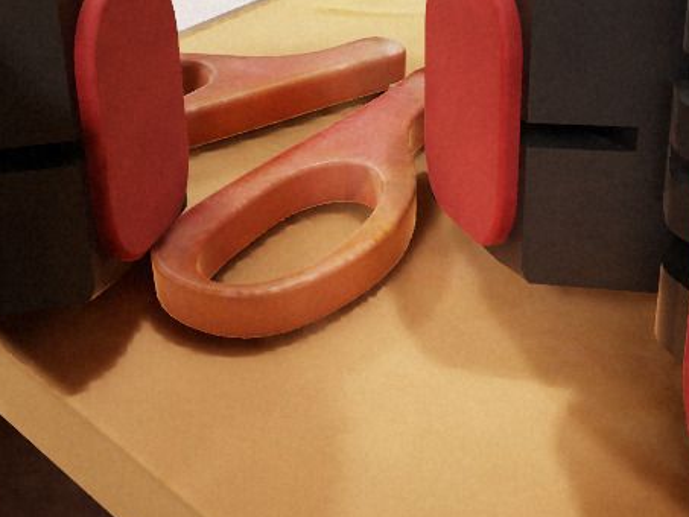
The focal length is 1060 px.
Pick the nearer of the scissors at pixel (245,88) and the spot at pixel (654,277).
The spot at pixel (654,277).

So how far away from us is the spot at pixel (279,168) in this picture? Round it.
16 cm.

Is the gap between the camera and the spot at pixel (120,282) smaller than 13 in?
Yes.

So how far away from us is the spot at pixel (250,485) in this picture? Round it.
12 cm.

